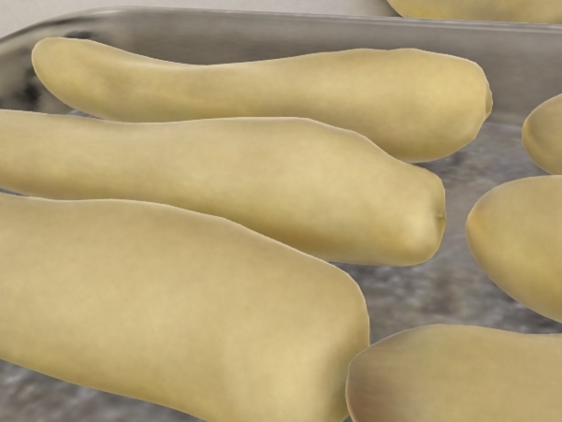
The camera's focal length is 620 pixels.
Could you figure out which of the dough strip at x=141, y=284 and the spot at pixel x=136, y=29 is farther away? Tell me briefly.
The spot at pixel x=136, y=29, it's more distant.
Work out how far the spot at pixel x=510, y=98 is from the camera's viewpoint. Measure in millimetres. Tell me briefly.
Approximately 176 millimetres.
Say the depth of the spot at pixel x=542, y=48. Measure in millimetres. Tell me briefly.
The depth is 170 millimetres.
